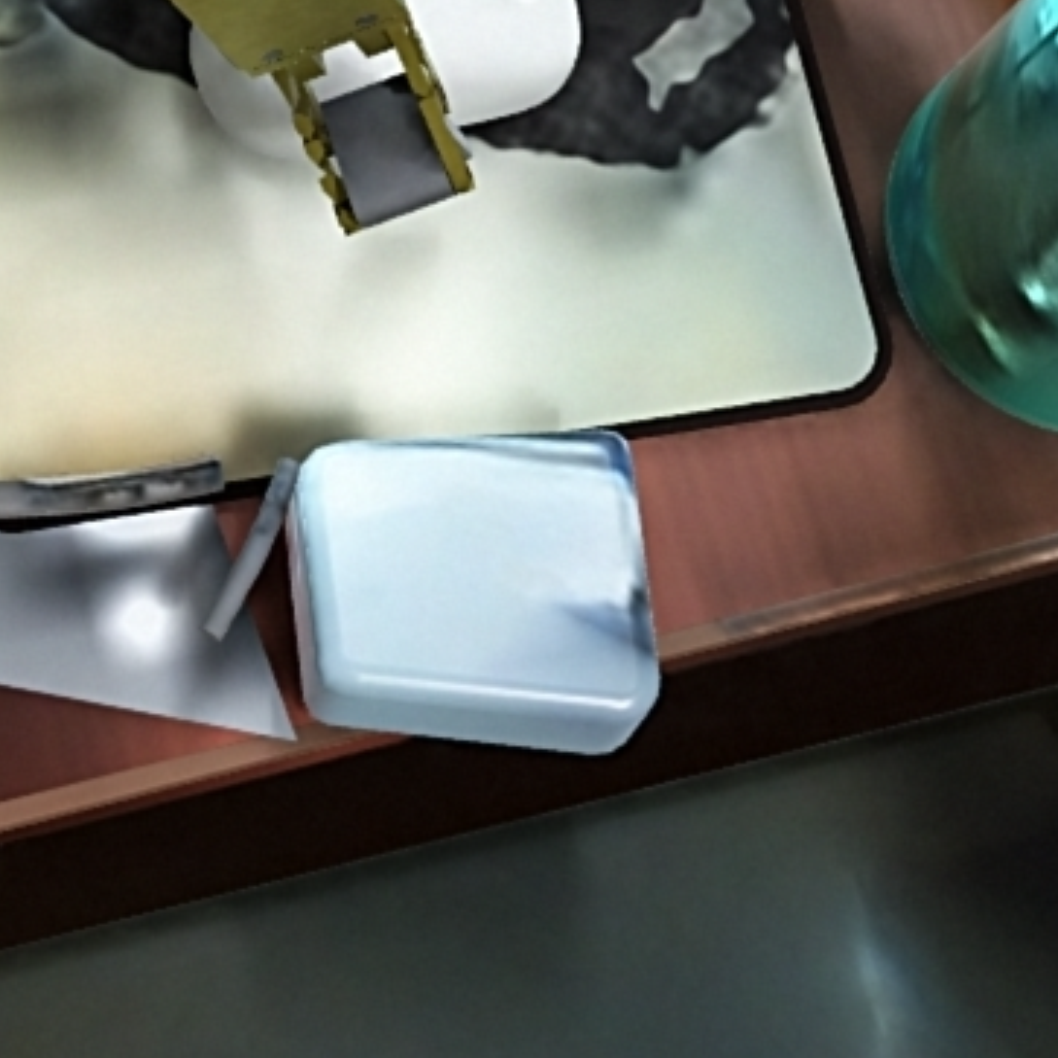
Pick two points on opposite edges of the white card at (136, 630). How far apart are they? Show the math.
Actual span ≈ 4.8 cm
Edges: (134, 711), (141, 515)
Apparent span = sqrt((141 - 134)^2 + (711 - 515)^2) = 196 px
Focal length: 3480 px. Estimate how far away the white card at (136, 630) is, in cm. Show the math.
Depth = focal length * actual span / apparent span = 3480 * 4.8 / 196 = 85.2 cm
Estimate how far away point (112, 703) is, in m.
0.840
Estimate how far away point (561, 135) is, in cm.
92.2
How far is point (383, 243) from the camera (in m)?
0.900
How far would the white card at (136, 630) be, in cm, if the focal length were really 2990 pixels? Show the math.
Depth = focal length * actual span / apparent span = 2990 * 4.8 / 196 = 73.2 cm
